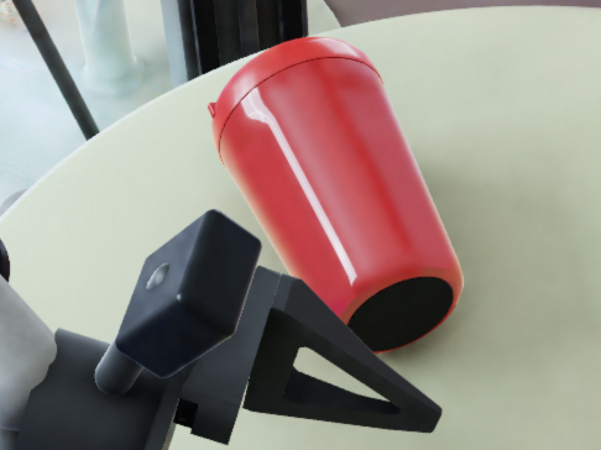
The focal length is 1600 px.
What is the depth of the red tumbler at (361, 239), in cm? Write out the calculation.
Physical span ≈ 13.9 cm
Opposite edges: (278, 73), (413, 342)
Span in pixels = √((413 - 278)² + (342 - 73)²) = 301 px
Distance from the camera = focal length × physical span / span in pixels = 1600 × 13.9 / 301 = 73.9 cm
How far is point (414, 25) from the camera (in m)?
0.888
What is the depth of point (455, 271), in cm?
70.9
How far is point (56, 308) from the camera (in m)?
0.788
